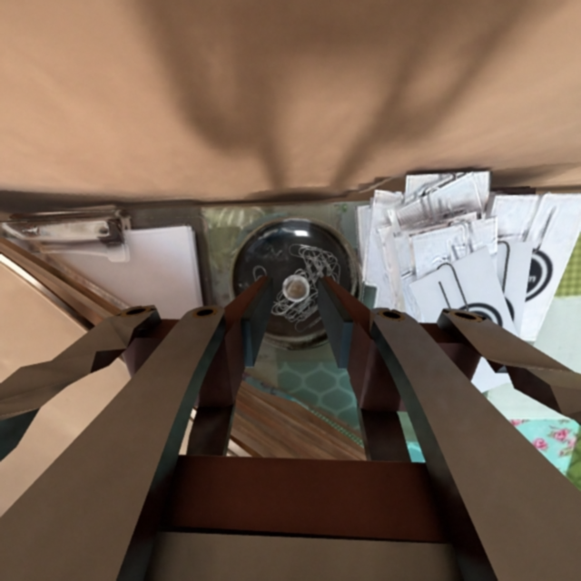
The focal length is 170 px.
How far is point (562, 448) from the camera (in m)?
0.149
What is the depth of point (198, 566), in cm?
1.2
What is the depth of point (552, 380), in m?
0.023
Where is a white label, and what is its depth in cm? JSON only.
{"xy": [453, 244], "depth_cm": 9.7}
